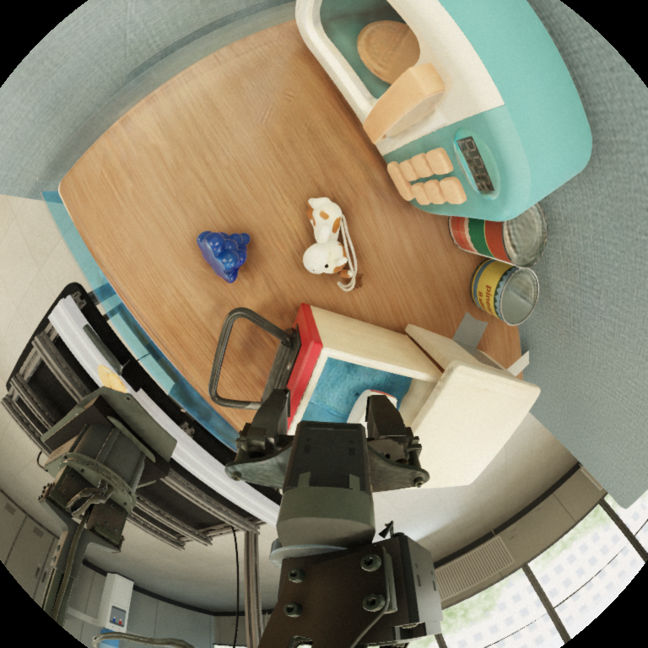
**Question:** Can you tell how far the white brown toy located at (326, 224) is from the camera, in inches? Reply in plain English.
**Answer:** About 8.3 inches.

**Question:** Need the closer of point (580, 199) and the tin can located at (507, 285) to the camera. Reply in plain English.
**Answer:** Point (580, 199) is nearer the lens.

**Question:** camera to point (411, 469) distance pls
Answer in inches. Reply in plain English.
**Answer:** It's 4.4 inches away.

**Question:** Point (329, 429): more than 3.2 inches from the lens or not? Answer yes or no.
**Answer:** yes

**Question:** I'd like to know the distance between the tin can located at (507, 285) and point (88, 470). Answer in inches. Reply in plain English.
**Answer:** About 18.1 inches apart.

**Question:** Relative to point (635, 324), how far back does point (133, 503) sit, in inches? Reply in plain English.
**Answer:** Looks like 3.5 inches.

